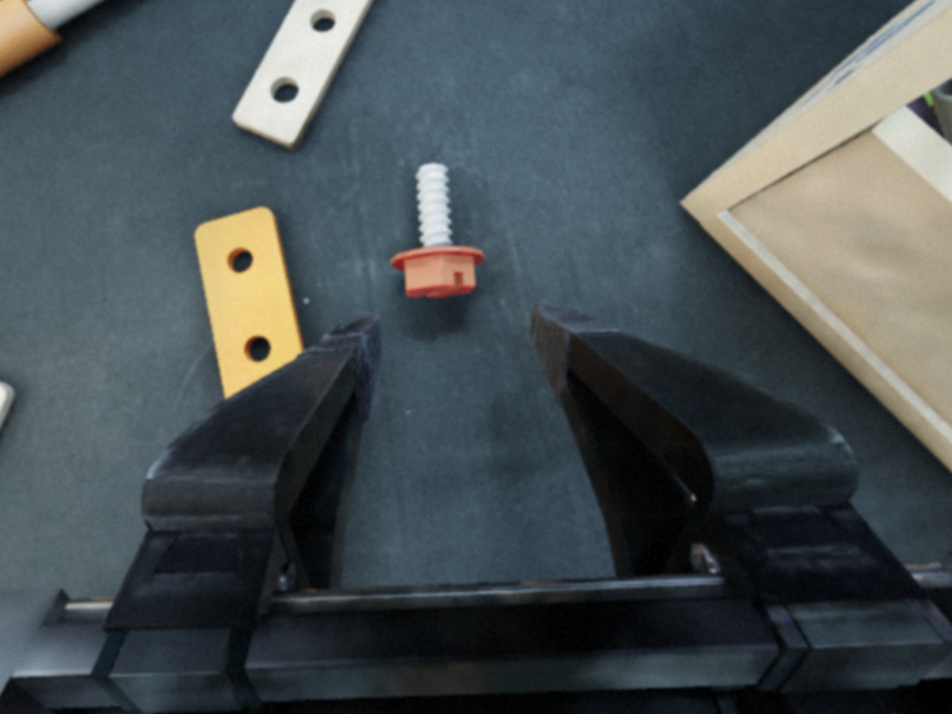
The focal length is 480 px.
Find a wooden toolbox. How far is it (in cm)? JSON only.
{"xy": [933, 291], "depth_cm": 13.7}
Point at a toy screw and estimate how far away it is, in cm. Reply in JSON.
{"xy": [445, 276], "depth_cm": 16.1}
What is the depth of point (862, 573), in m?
0.060
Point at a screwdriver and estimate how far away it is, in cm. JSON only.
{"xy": [12, 28], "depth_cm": 19.6}
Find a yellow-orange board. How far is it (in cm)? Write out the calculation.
Pixel: (248, 299)
Opposite edges: (208, 310), (292, 292)
Size in the image = √((292 - 208)² + (310 - 292)²) = 86 px
Physical size ≈ 3.3 cm
Depth = focal length · physical size / size in the image = 480 · 3.3 / 86 = 18.4 cm
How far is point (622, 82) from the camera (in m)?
0.205
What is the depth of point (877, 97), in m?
0.113
